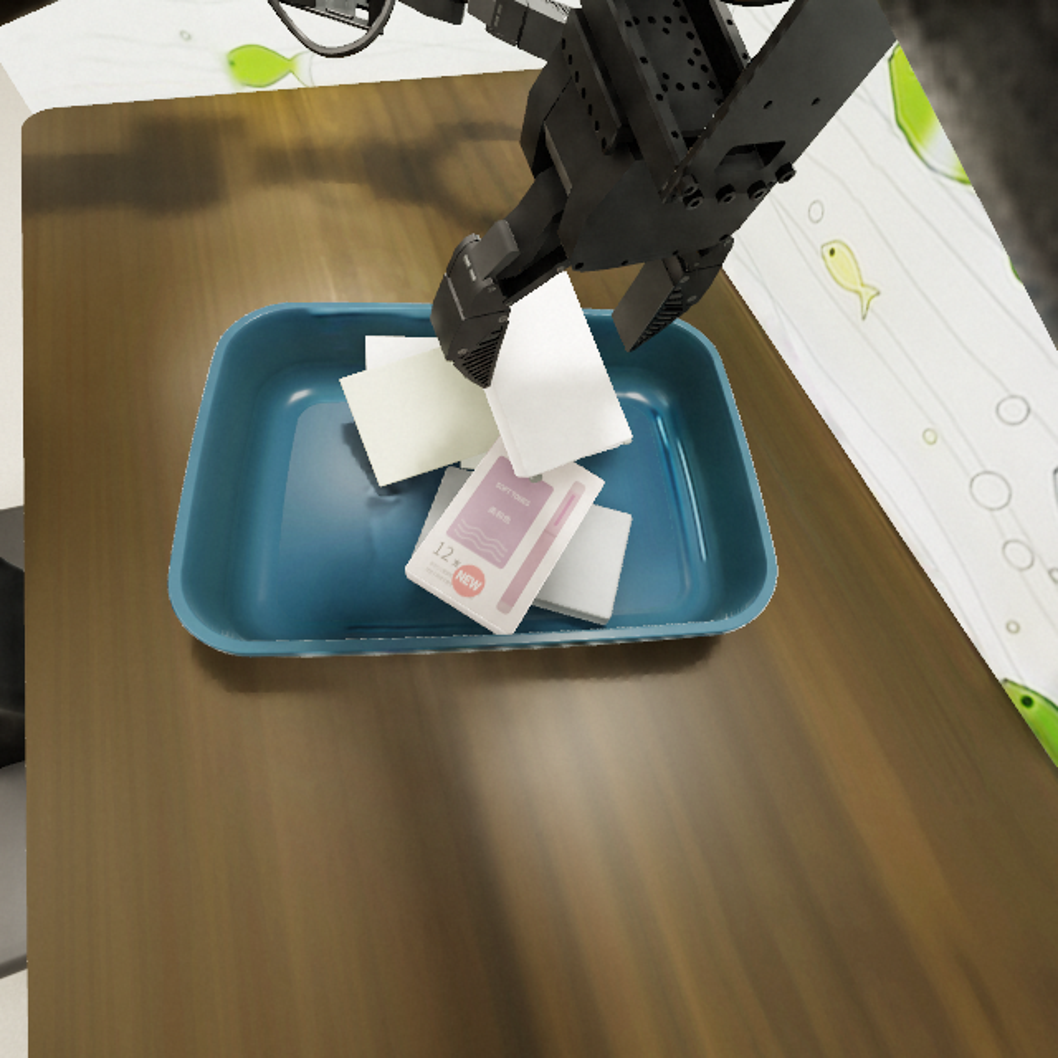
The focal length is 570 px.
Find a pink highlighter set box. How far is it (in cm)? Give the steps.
Pixel: (516, 551)
Opposite edges: (455, 497), (557, 561)
Size in pixels = sqrt((557 - 455)**2 + (561 - 497)**2) = 120 px
Actual size ~ 7.5 cm
Distance = focal length * actual size / size in pixels = 570 * 7.5 / 120 = 35.6 cm
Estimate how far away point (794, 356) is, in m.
0.511
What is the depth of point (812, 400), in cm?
50.3
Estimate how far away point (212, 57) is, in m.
0.573
